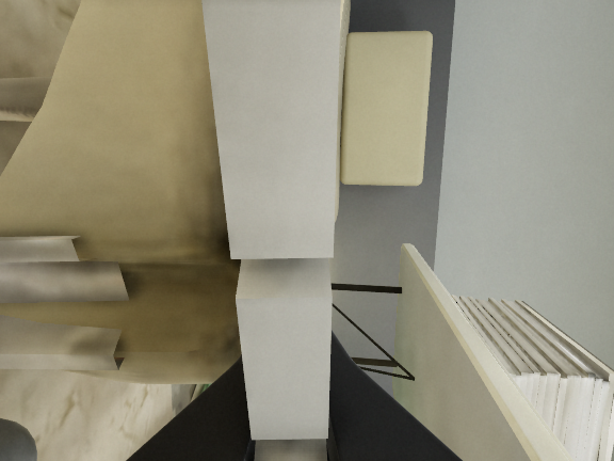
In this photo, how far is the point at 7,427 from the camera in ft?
1.081

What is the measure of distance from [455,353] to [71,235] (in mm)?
703

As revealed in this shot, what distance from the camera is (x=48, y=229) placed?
0.120 meters

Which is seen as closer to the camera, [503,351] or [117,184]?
[117,184]

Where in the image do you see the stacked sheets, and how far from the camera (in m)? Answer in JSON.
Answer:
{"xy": [584, 379], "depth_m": 0.638}

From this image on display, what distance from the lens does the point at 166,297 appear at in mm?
148

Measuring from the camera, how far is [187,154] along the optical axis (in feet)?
0.392

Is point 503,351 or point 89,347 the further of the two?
point 503,351

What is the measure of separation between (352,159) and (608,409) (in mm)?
1414

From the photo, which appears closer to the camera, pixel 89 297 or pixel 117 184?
pixel 117 184

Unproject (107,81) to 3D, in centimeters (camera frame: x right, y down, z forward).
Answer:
(-6.2, -4.6, 12.0)

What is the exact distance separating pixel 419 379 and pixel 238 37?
3.592 ft

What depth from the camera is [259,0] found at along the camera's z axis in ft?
0.096

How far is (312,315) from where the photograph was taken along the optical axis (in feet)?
0.142

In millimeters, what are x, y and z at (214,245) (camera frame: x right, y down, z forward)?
(-30, 5, 127)

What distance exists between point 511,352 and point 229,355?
27.73 inches

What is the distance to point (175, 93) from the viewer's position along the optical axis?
120 millimetres

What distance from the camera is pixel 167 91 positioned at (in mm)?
119
